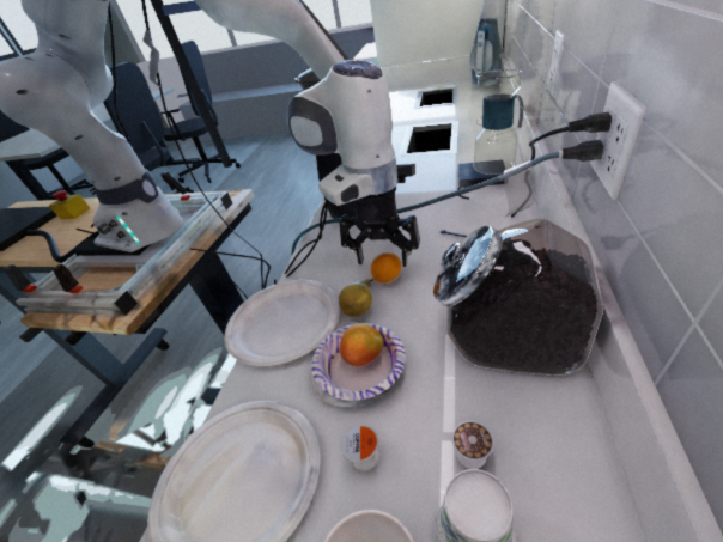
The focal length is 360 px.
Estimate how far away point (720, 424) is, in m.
0.29
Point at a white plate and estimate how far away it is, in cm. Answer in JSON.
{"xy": [259, 472], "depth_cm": 49.1}
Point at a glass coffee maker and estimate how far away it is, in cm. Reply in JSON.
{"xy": [500, 138], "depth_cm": 90.0}
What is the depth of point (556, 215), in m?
0.72
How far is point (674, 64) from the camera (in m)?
0.36
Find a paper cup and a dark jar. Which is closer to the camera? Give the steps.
Paper cup: at (374, 541), depth ≈ 36.8 cm
Dark jar: at (520, 326), depth ≈ 48.1 cm
Depths: 36.8 < 48.1
Answer: paper cup
